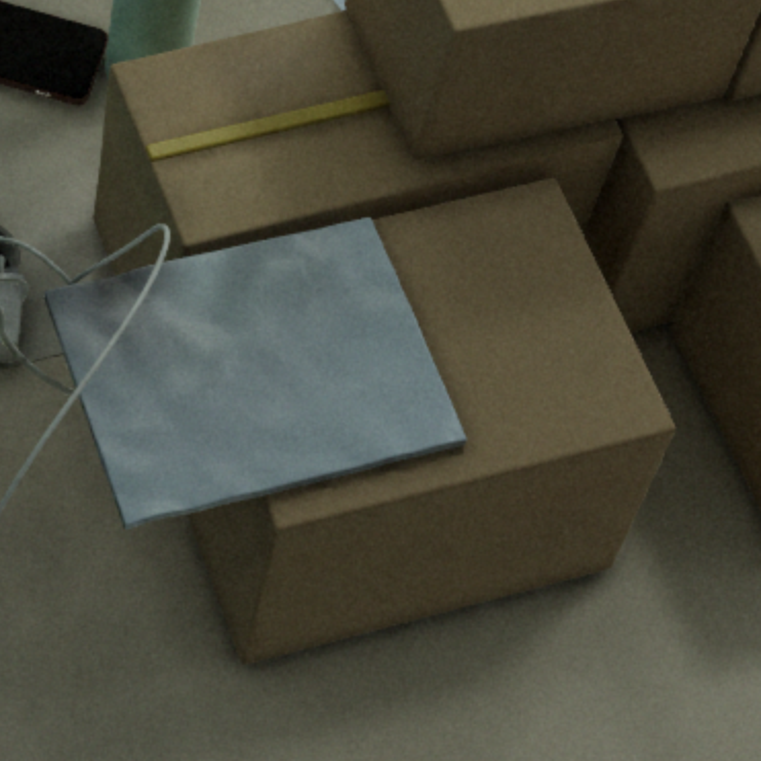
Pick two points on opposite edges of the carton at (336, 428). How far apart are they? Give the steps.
True size ≈ 39.8 cm
Endpoints: (110, 488), (637, 349)
Size in pixels = √((637 - 110)² + (488 - 349)²) = 545 px
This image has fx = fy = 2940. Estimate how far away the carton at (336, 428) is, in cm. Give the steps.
Distance = focal length · true size / size in pixels = 2940 · 39.8 / 545 = 214.7 cm
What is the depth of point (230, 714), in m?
2.157
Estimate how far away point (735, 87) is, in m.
2.212
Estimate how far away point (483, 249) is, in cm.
214.7
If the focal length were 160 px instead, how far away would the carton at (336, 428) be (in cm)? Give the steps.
Distance = focal length · true size / size in pixels = 160 · 39.8 / 545 = 11.7 cm
